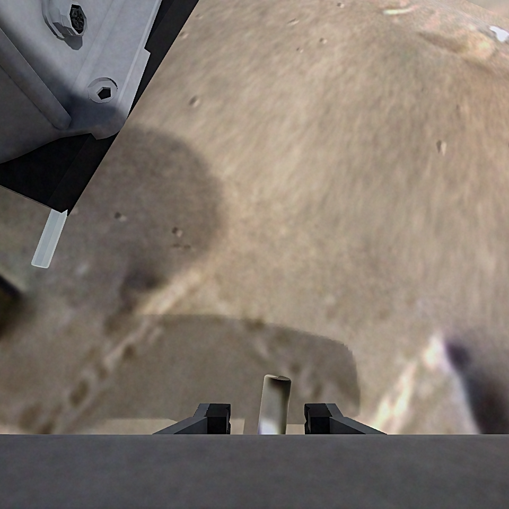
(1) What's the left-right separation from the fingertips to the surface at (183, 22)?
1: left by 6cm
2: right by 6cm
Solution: 1: left by 6cm
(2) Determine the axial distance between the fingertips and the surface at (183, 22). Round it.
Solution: 3cm.
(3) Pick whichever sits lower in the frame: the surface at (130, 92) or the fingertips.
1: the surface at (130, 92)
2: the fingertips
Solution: 2: the fingertips
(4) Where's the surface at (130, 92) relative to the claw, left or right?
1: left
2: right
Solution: 1: left
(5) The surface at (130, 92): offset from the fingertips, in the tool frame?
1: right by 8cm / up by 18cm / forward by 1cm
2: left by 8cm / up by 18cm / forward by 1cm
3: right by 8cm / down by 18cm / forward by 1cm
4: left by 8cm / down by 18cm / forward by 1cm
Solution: 2: left by 8cm / up by 18cm / forward by 1cm
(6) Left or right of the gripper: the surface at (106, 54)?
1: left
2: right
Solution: 1: left
